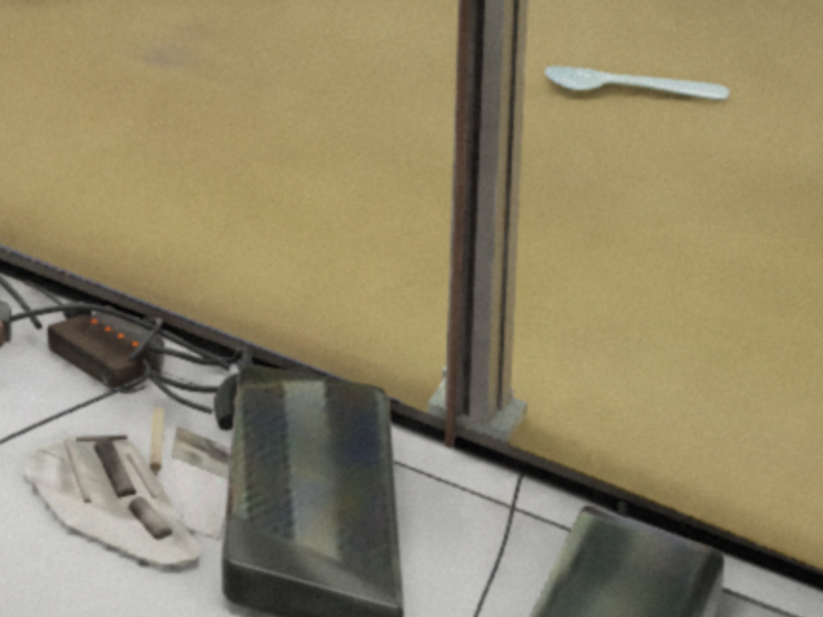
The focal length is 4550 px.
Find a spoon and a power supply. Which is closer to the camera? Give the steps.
Spoon: pixel (581, 81), depth ~ 397.6 cm
Power supply: pixel (316, 514), depth ~ 346.6 cm
Depths: 346.6 < 397.6
Answer: power supply
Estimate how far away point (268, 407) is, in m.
3.568
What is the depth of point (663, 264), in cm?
376.7
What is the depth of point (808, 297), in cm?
373.0
